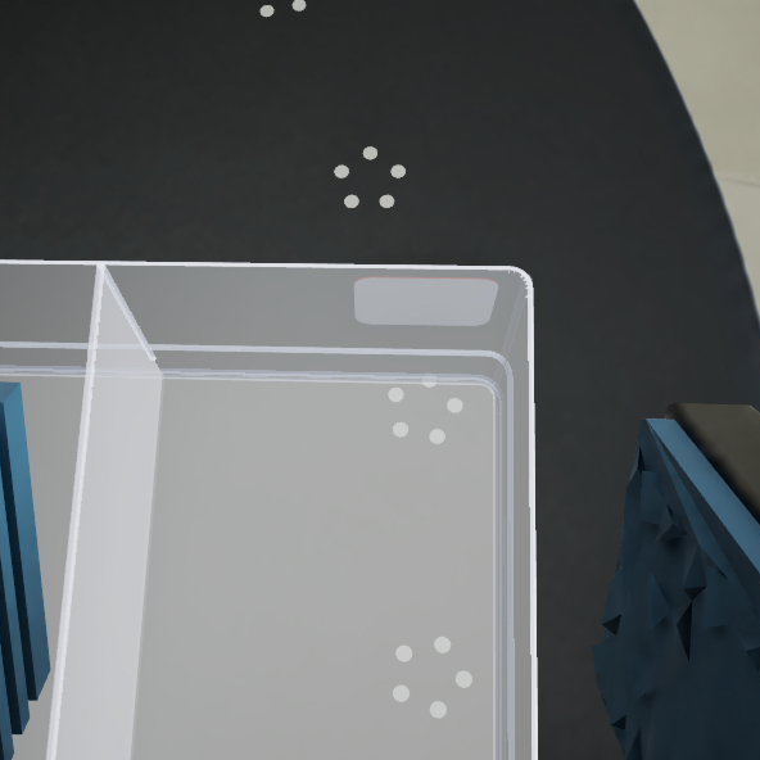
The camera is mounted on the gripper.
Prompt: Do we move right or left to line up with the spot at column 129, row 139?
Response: left

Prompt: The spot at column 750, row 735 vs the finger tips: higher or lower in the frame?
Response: lower

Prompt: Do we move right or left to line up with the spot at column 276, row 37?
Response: left

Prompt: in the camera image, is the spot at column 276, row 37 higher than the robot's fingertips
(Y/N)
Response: Y

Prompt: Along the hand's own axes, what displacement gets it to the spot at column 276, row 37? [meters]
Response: 0.013 m left; 0.029 m up; 0.189 m forward

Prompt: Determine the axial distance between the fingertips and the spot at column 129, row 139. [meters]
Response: approximately 0.174 m

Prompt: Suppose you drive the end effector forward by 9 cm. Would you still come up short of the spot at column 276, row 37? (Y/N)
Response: Y

